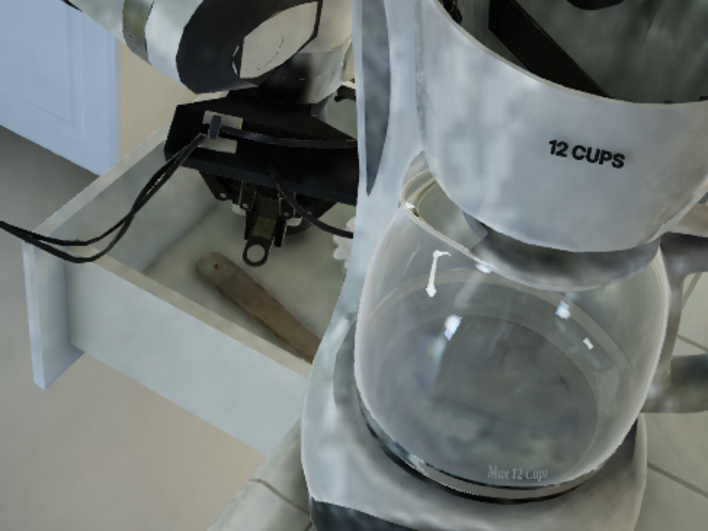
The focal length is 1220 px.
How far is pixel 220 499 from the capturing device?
5.683 feet

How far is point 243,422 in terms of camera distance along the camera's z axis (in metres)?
0.888

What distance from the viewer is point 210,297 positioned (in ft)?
3.258

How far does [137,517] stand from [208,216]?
0.764m

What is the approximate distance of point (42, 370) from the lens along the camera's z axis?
0.928m

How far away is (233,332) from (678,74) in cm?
39.9

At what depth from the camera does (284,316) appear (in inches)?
38.48

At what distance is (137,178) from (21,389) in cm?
99.2

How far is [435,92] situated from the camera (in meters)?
0.476

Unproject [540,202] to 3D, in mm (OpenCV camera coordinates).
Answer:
(72, -24, 472)

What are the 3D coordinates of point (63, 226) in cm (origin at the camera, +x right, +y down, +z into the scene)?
(-20.5, -2.8, 86.0)

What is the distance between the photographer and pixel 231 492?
174.3cm

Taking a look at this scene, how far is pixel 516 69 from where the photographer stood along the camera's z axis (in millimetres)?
433

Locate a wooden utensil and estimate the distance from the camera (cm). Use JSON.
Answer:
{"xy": [294, 329], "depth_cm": 96.9}

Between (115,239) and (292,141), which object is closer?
(115,239)

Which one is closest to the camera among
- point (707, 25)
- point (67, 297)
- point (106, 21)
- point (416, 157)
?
point (707, 25)

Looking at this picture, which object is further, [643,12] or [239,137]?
[239,137]

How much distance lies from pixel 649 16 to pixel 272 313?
1.649 feet
